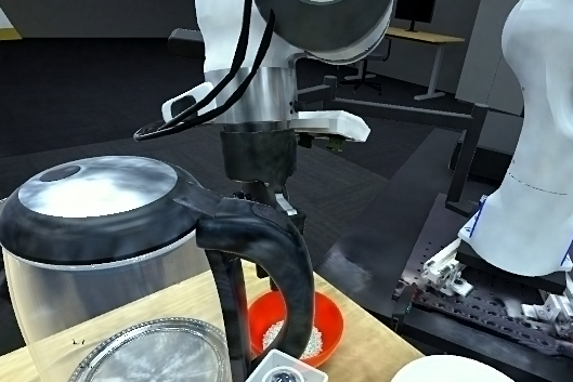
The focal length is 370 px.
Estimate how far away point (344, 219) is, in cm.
218.0
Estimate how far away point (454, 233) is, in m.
0.826
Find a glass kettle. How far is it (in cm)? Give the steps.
Location: (165, 329)
Edges: (30, 355), (305, 243)
Size in pixels = √((305 - 30)² + (355 - 243)²) = 297 px
Actual size ≈ 19.0 cm
Distance from the camera = focal length · actual size / size in pixels = 370 · 19.0 / 297 = 23.7 cm
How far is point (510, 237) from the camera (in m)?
0.593
